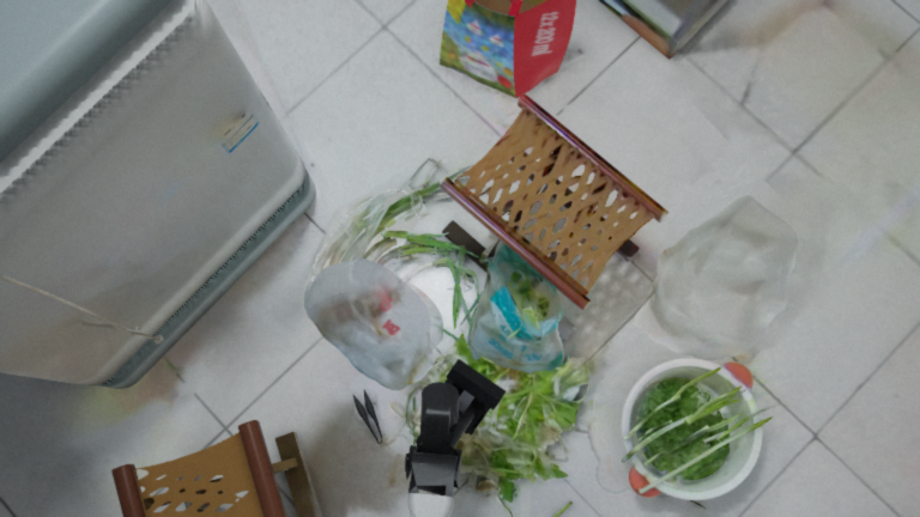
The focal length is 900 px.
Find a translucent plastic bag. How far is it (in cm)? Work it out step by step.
Location: (707, 305)
Opposite edges: (667, 347), (777, 216)
Apparent size = sqrt((777 - 667)^2 + (347 - 216)^2) = 171 px
Real size: about 34.8 cm
Distance from the camera = focal length * real size / apparent size = 900 * 34.8 / 171 = 183.2 cm
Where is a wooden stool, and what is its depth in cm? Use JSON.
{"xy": [234, 463], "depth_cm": 145.9}
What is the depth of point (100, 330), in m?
1.458
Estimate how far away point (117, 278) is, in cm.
137.2
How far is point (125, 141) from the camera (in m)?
1.115
